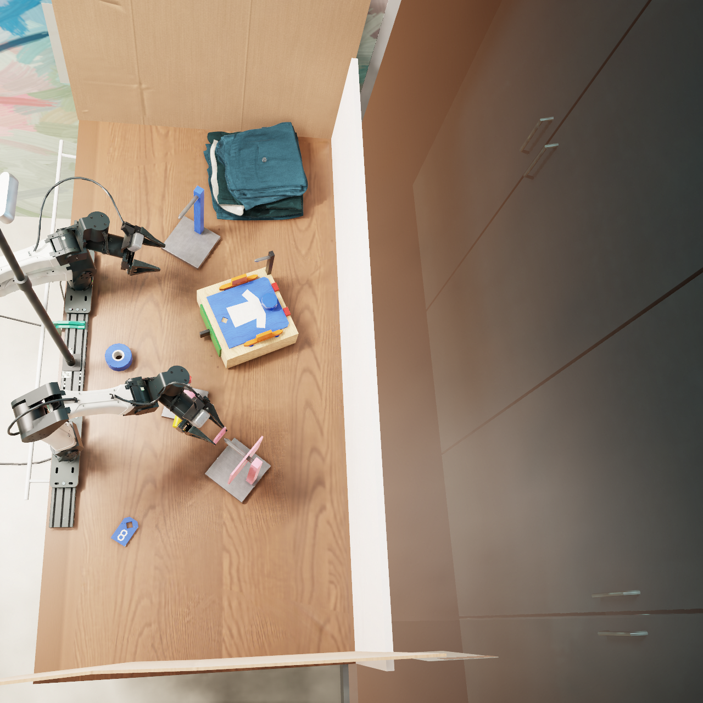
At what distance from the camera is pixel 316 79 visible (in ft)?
7.521

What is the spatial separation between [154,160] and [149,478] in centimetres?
100.9

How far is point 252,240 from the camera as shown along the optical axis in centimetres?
237.8

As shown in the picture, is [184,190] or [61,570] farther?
[184,190]

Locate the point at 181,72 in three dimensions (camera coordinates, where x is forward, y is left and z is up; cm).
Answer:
(223.5, 49.9, 82.0)

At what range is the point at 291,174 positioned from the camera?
2360mm

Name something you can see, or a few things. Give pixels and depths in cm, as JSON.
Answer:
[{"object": "blue roll", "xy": [112, 350], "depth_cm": 214.5}, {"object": "blue board", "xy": [239, 298], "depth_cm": 221.3}, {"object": "teal folded shorts", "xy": [272, 162], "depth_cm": 236.0}, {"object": "dark folded clothes", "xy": [294, 207], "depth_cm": 238.4}, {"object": "stand", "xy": [197, 238], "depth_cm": 232.9}, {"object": "wooden box", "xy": [236, 353], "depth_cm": 216.1}]

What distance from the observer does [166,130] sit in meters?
2.452

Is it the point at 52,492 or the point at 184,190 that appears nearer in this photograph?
the point at 52,492

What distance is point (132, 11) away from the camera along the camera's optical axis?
2.019 m

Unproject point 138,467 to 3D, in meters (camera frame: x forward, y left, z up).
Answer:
(2.085, 0.583, -0.318)

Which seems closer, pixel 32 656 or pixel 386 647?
pixel 386 647

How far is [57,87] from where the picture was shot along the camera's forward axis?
232.9 centimetres

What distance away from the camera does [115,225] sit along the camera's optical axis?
231.0cm

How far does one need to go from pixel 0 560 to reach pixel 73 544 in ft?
2.687

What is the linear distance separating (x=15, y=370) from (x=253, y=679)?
4.652 ft

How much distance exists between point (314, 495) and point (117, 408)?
640mm

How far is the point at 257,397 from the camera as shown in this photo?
2213 millimetres
